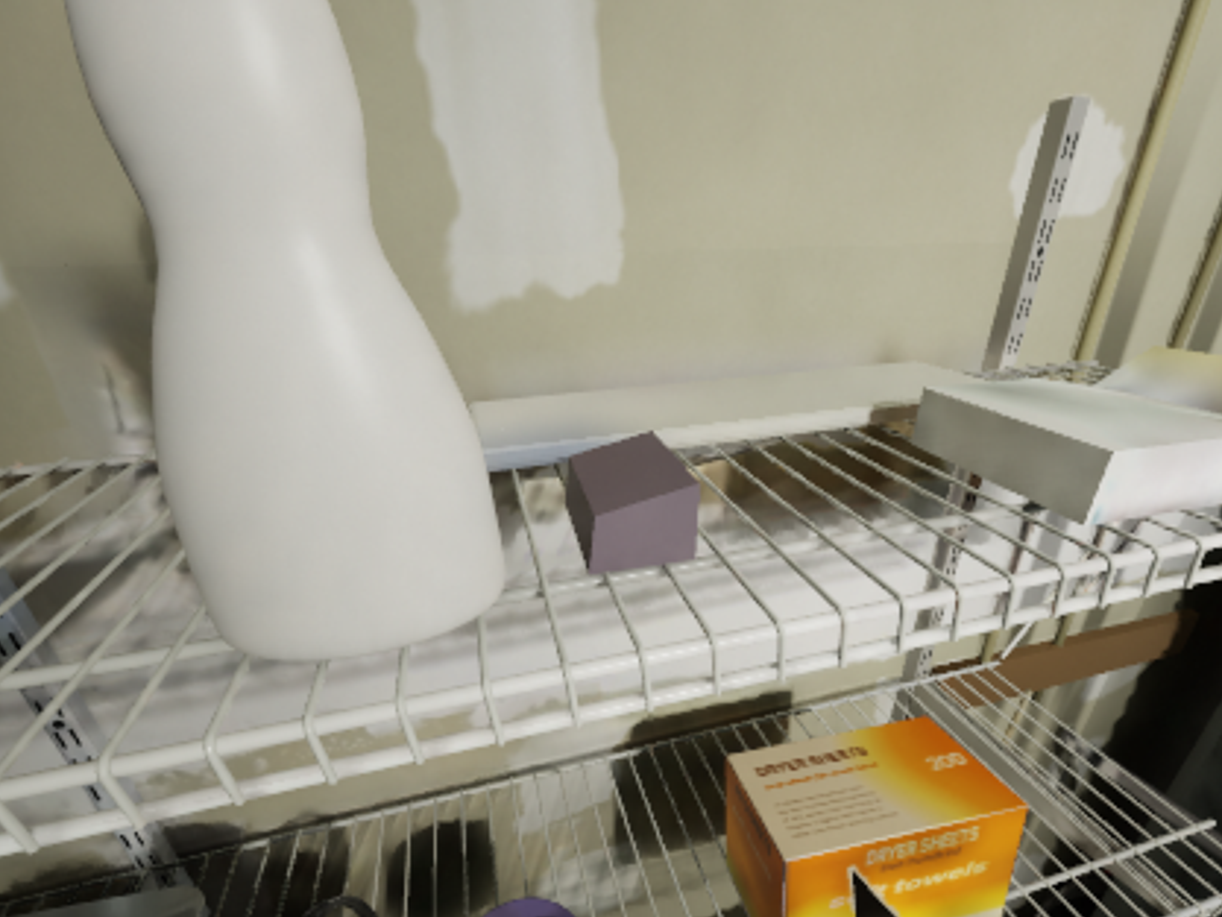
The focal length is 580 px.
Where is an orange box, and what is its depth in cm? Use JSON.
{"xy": [807, 871], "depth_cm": 38.1}
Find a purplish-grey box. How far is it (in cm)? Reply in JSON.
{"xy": [616, 517], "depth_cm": 22.3}
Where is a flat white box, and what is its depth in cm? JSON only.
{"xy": [1141, 443], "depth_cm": 25.1}
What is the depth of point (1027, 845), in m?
1.115
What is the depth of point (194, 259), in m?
0.145
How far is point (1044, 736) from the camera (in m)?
0.949
